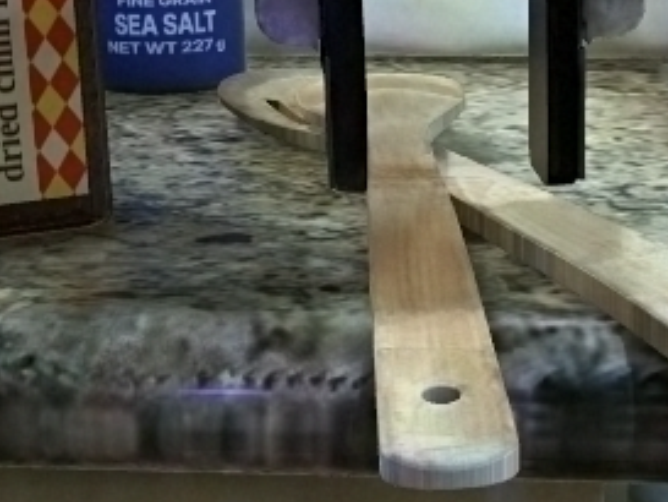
- depth order the point at [223, 13] vs the wooden spoon at [446, 434] - farther: the point at [223, 13]
- the point at [15, 111] distance from lens: 38.2 cm
- the point at [91, 383]/the point at [143, 194] farther from lens: the point at [143, 194]
- the point at [515, 353] compared to the point at [121, 268], nearer: the point at [515, 353]
